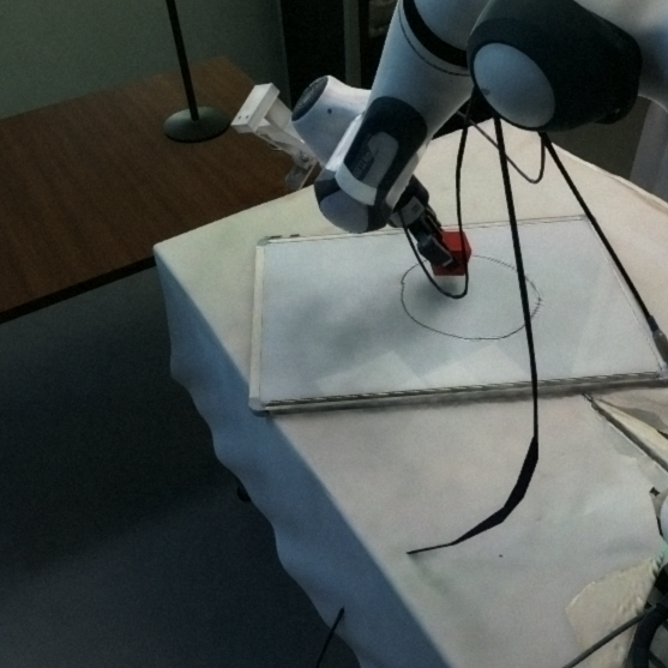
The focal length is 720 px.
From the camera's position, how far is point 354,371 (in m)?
1.044

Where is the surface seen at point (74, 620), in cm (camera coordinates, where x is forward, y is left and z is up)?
(159.0, 57.7, -63.9)

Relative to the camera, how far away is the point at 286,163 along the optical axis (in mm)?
1535

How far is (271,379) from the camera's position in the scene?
1042 mm

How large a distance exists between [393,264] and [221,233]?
33.2 centimetres

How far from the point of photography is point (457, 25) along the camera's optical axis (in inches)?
22.89

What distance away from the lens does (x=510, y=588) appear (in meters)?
0.804

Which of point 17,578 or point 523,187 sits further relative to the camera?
point 17,578

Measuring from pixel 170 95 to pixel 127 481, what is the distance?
3.184 ft

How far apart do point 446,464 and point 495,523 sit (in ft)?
0.589

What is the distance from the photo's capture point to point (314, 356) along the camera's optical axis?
106.9 centimetres

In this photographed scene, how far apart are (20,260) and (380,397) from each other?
762mm

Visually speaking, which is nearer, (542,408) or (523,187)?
(542,408)

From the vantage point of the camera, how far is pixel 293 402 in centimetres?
99.9

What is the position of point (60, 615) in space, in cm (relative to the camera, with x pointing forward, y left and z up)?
(160.0, 61.3, -63.2)

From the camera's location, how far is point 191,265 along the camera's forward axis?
126.3 centimetres

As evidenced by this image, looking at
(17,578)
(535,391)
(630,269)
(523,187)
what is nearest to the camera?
(535,391)

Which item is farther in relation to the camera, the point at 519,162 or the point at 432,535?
the point at 519,162

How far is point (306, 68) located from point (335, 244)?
1.711m

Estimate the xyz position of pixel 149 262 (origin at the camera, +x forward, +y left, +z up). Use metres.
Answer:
(1.339, 0.339, 0.131)

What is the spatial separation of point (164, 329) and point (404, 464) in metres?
1.473

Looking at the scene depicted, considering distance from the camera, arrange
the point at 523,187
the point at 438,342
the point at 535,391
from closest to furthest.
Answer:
1. the point at 535,391
2. the point at 438,342
3. the point at 523,187

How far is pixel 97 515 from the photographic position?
178.5 cm
